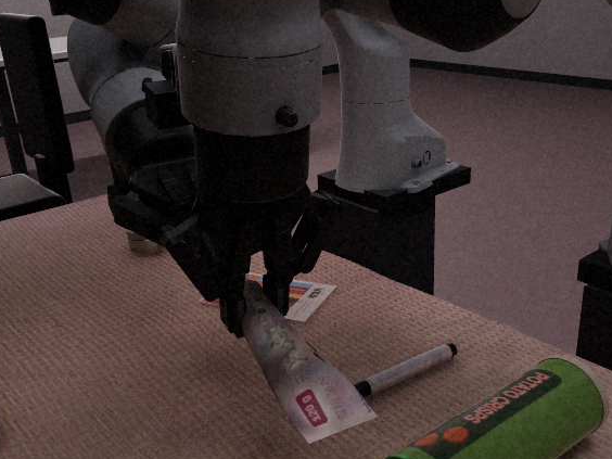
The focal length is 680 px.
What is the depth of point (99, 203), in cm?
116.6
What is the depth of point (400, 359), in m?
0.68
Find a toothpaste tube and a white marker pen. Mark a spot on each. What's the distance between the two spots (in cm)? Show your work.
Toothpaste tube: pixel (329, 396), depth ≈ 44.3 cm
White marker pen: pixel (424, 360), depth ≈ 64.8 cm
Difference in the image plane ≈ 9.4 cm
Depth difference = 64.8 − 44.3 = 20.5 cm
Straight-line distance = √(difference in the image plane² + depth difference²) = √(9.4² + 20.5²) = 22.6 cm
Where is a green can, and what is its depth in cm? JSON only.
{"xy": [546, 407], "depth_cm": 50.0}
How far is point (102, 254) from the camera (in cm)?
96.1
